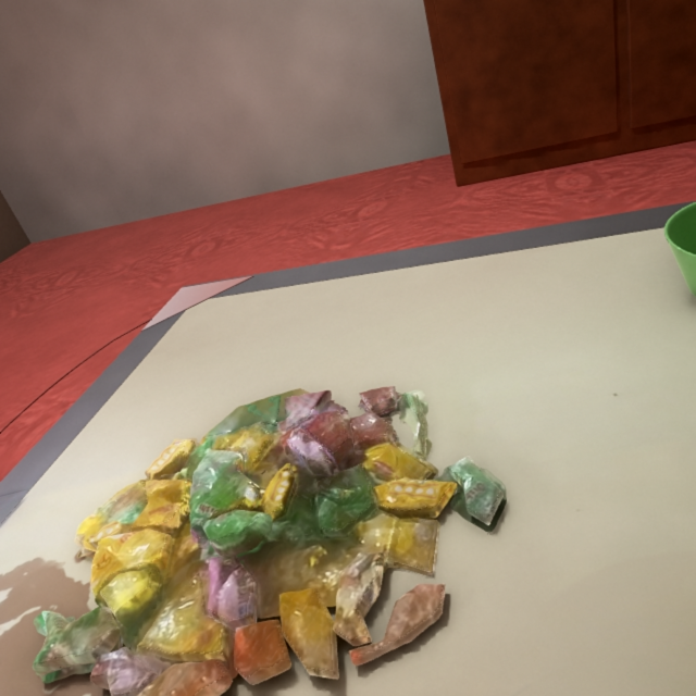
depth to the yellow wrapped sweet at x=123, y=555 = 24.9 cm.
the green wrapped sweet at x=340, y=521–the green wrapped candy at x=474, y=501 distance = 5.6 cm.
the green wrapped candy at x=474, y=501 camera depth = 23.9 cm.
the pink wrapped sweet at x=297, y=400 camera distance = 32.8 cm.
